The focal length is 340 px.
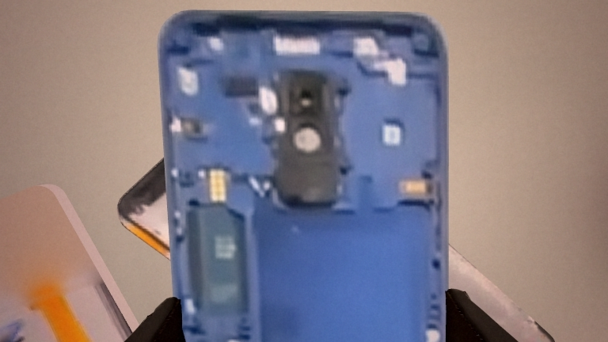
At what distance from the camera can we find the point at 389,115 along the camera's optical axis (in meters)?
0.093

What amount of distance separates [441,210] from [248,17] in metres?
0.074

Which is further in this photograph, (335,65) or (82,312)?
(82,312)

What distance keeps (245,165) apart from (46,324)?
0.405 ft

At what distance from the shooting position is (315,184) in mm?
94

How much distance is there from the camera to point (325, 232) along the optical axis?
0.310 feet

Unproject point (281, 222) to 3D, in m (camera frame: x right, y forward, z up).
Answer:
(-0.006, 0.094, -0.014)

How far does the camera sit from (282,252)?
0.095 metres

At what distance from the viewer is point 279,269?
95mm

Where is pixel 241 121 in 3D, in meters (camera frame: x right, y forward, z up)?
(-0.017, 0.093, 0.014)

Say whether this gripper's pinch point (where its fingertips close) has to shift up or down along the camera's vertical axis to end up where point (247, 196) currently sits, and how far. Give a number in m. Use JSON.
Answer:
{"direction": "up", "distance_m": 0.032}

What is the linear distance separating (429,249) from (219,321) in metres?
0.062

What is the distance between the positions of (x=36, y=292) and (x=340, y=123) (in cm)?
14.5

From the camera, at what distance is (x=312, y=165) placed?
0.307 ft

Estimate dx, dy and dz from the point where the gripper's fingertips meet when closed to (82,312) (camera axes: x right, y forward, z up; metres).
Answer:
(-0.095, 0.044, -0.019)

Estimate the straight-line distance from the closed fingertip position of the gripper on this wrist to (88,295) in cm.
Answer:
10.2

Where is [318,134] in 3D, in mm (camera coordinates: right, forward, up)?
(4, 93, 10)

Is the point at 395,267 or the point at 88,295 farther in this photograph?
the point at 88,295

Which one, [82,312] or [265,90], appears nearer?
[265,90]

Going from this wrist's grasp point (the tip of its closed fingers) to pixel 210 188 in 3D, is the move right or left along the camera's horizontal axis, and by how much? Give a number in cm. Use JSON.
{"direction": "left", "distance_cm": 2.8}

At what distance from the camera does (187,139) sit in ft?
0.308

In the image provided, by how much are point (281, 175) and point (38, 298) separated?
126 millimetres

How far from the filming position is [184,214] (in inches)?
3.73

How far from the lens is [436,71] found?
9.2 centimetres

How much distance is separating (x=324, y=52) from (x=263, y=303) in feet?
0.233
